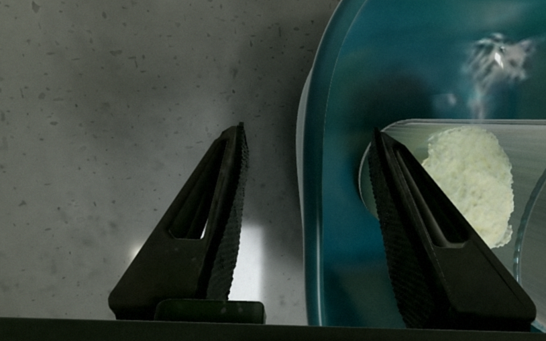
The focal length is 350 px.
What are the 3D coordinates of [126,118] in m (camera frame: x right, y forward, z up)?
(-0.071, 0.171, 0.025)

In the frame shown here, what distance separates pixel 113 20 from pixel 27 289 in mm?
133

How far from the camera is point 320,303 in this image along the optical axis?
0.130 metres

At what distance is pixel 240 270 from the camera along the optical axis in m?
0.207

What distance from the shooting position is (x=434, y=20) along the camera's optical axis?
185mm

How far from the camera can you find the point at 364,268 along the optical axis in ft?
0.754

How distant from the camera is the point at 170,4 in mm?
166

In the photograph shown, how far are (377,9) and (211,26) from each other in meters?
0.080

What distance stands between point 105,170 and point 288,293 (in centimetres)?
12.9

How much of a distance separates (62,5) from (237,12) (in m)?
0.077

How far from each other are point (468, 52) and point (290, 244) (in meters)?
0.171

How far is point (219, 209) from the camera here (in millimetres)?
93

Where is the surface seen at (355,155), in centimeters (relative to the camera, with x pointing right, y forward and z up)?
(5.1, 21.2, 0.9)

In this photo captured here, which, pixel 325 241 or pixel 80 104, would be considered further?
pixel 325 241

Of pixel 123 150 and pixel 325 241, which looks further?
pixel 325 241

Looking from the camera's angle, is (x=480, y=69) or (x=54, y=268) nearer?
(x=54, y=268)

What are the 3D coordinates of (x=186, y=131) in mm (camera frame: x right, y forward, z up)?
(-44, 181, 20)

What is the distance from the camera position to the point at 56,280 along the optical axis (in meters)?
0.176

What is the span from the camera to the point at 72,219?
17.2 centimetres

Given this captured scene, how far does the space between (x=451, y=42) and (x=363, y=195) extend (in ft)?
0.367

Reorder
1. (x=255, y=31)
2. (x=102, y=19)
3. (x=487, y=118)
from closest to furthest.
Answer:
(x=102, y=19) → (x=255, y=31) → (x=487, y=118)

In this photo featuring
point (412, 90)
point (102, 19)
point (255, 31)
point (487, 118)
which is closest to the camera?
point (102, 19)

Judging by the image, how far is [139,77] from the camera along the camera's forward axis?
0.169 meters
